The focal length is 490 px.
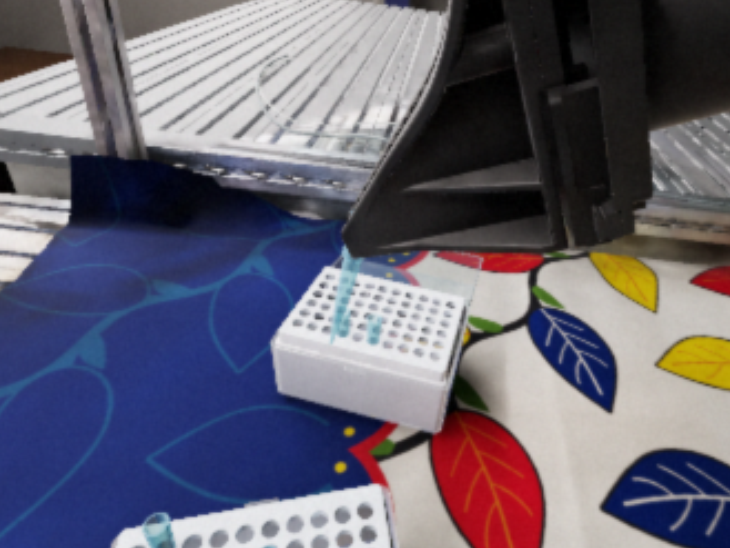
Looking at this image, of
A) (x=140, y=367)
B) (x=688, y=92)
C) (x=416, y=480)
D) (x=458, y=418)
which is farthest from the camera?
(x=140, y=367)

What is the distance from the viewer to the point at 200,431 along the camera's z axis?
345mm

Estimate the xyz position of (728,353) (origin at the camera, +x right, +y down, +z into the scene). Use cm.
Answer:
(32.6, 7.2, 39.6)

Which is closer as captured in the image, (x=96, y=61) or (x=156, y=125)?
(x=96, y=61)

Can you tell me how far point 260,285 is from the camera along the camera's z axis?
0.466 metres

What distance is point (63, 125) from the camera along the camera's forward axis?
1.809 ft

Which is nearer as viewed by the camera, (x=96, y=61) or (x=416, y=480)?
(x=416, y=480)

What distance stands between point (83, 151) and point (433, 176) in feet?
1.646

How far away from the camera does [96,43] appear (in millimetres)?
439

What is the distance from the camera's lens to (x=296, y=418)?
1.155ft

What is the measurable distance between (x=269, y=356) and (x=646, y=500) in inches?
11.05

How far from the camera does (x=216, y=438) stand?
341mm

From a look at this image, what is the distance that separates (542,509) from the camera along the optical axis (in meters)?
0.296

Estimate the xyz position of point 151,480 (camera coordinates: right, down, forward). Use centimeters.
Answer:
(-12.0, 11.9, 32.0)

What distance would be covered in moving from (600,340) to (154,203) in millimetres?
447

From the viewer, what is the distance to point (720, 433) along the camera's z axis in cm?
33.3

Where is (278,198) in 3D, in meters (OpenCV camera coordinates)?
(-0.089, -0.085, 0.549)

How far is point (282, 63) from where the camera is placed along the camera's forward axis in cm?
82.0

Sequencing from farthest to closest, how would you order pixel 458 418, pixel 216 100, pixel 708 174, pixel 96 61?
pixel 216 100 → pixel 708 174 → pixel 96 61 → pixel 458 418

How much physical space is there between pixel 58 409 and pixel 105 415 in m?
0.031

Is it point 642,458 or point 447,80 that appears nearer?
point 447,80

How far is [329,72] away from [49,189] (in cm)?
42.4

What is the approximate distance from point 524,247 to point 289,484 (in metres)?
0.232
